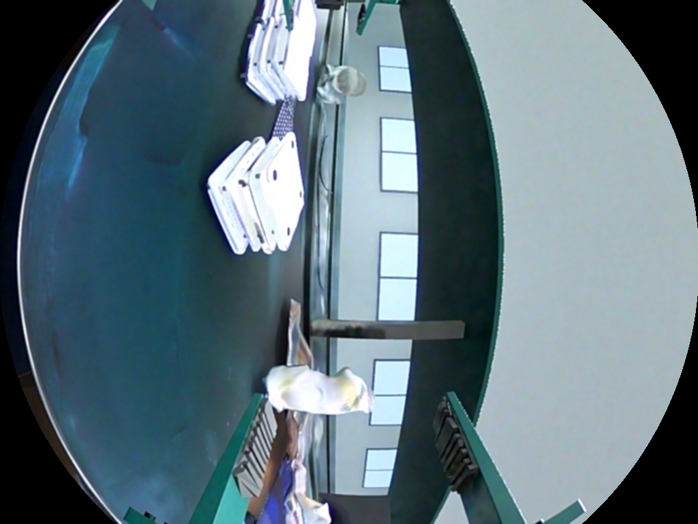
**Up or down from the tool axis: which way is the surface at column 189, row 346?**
Down.

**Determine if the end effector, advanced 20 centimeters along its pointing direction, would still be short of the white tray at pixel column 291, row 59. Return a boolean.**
True

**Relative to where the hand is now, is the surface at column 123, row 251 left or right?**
Left.

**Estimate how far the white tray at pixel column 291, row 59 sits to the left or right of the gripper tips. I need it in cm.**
Left by 8.5 centimeters.

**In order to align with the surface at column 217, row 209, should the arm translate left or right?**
Left.

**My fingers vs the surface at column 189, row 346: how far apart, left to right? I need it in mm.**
Left by 176 millimeters.

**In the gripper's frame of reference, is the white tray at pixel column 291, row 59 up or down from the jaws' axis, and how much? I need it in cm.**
Up by 31.2 centimeters.

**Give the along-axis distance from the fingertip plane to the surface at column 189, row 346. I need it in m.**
0.104 meters.

